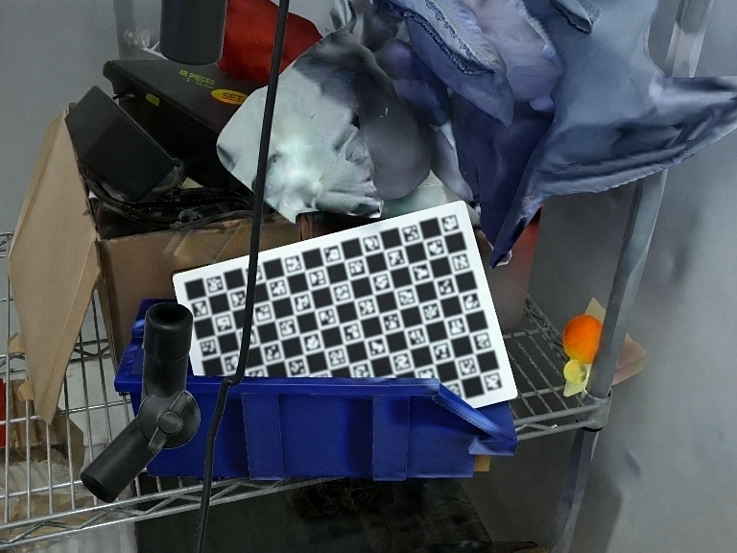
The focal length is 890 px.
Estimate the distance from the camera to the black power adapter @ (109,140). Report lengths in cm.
About 97.1 centimeters.
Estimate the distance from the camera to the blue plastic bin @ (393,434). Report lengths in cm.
About 81.4 centimeters.
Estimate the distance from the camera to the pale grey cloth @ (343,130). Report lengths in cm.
About 86.0 centimeters.
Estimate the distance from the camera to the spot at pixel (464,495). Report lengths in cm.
About 142.1 centimeters.
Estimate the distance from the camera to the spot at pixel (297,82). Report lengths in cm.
About 87.5 centimeters.
